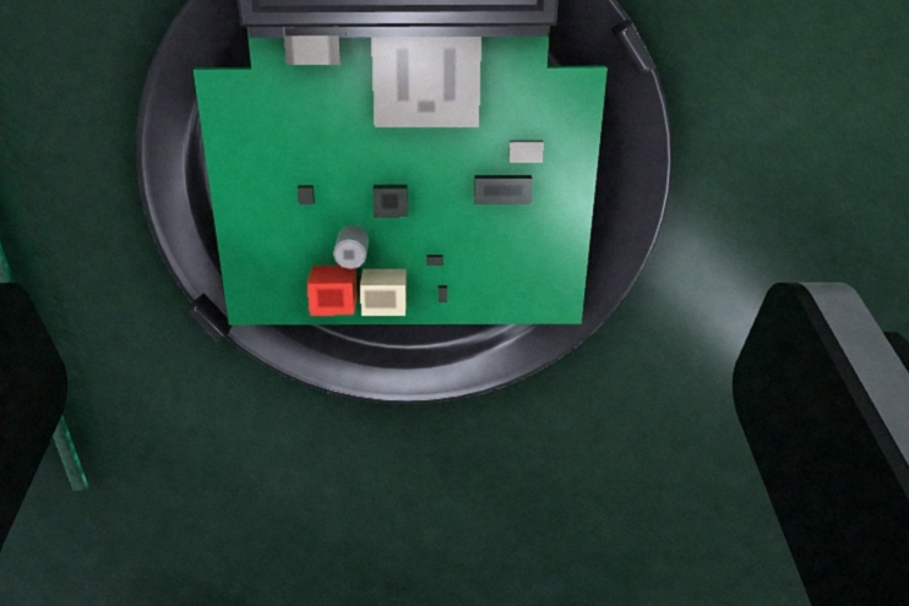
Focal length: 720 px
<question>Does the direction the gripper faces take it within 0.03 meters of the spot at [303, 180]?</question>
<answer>yep</answer>
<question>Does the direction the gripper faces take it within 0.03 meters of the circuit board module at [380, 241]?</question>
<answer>yep</answer>
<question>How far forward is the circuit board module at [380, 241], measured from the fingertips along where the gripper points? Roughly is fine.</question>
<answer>2 centimeters</answer>
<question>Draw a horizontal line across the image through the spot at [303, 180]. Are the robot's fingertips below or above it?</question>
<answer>below</answer>
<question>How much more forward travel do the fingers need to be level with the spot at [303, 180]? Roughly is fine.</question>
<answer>3 centimeters</answer>
